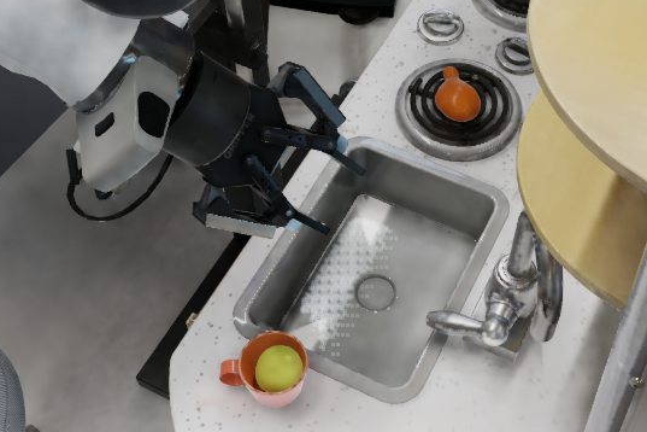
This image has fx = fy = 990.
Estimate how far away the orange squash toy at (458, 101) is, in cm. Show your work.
Physical size ≈ 5.0 cm
Endpoints: (442, 83), (473, 118)
Size in pixels = √((473 − 442)² + (118 − 83)²) = 47 px
Distance from the camera = focal length × physical size ÷ size in pixels = 990 × 5.0 ÷ 47 = 105.3 cm
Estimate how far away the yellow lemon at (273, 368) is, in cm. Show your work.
Physical size ≈ 3.8 cm
Endpoints: (255, 368), (302, 368)
Size in pixels = 302 − 255 = 47 px
Distance from the camera = focal length × physical size ÷ size in pixels = 990 × 3.8 ÷ 47 = 80.0 cm
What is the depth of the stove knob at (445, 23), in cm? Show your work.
Physical size ≈ 4.2 cm
Endpoints: (422, 23), (460, 23)
Size in pixels = 460 − 422 = 38 px
Distance from the camera = focal length × physical size ÷ size in pixels = 990 × 4.2 ÷ 38 = 109.4 cm
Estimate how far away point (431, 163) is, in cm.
100.3
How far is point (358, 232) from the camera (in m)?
1.03
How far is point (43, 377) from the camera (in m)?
1.44
